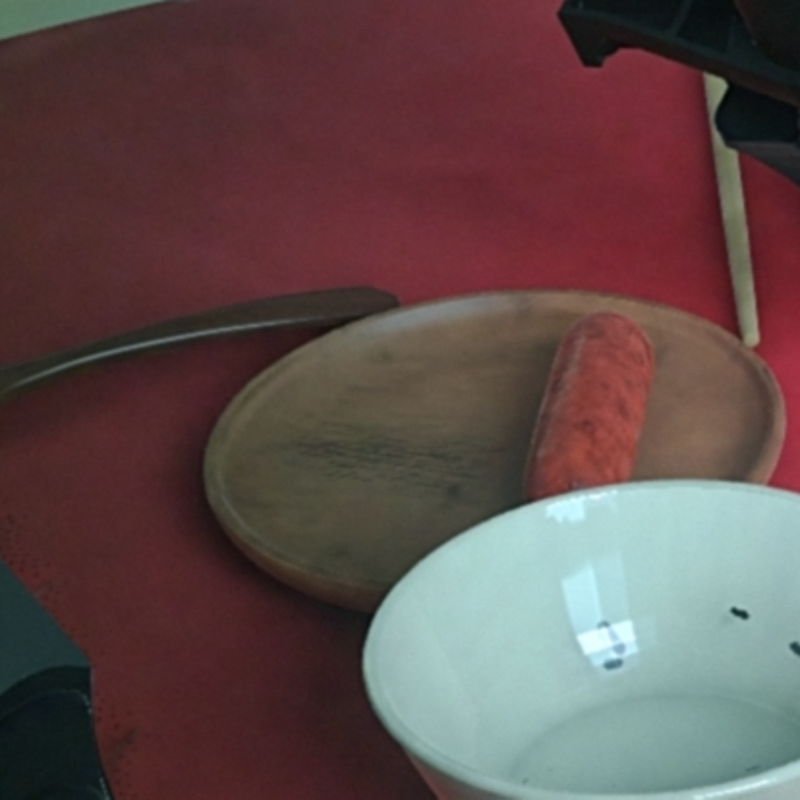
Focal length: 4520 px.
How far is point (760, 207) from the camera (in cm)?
129.7
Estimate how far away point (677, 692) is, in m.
1.068
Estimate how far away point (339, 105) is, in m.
1.363
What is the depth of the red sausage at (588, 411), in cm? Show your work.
Physical size ≈ 2.5 cm
Opposite edges: (543, 402), (641, 423)
Apparent size = √((641 − 543)² + (423 − 402)²) = 100 px
Distance = focal length × physical size ÷ apparent size = 4520 × 2.5 ÷ 100 = 113.0 cm
